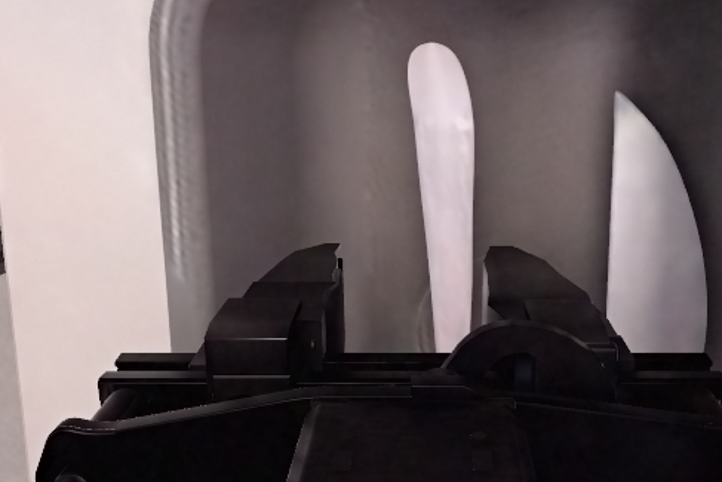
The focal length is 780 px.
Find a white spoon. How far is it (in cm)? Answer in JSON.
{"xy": [442, 187], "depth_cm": 21.4}
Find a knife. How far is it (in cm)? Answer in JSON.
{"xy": [641, 273], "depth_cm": 20.6}
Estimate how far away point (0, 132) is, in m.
0.191
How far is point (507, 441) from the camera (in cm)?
9.4
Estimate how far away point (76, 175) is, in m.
0.189
